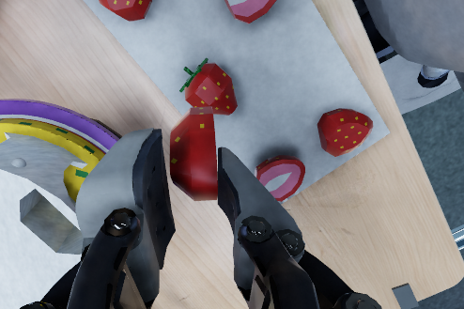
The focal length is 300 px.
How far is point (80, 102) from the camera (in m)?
0.273
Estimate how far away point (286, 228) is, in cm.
9.4
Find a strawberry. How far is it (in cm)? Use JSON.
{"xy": [198, 175], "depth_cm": 11.4}
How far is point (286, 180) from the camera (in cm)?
27.3
